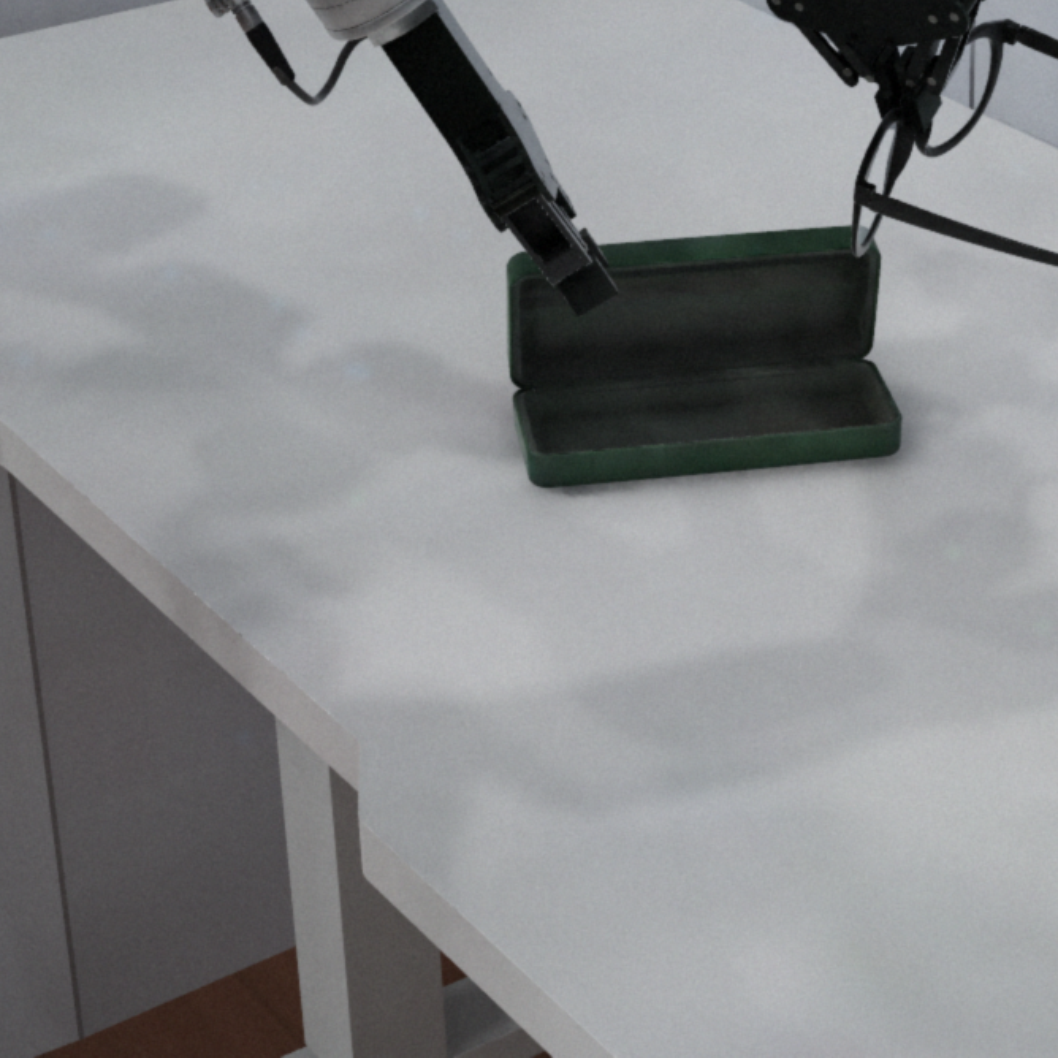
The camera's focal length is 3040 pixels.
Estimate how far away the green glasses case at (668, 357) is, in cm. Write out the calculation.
True size ≈ 16.1 cm
Opposite edges: (510, 372), (874, 339)
Size in the image = sqrt((874 - 510)^2 + (372 - 339)^2) = 365 px
Depth = focal length * true size / size in the image = 3040 * 16.1 / 365 = 134.1 cm
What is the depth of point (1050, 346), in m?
1.40
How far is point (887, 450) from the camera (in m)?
1.30
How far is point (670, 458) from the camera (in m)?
1.28
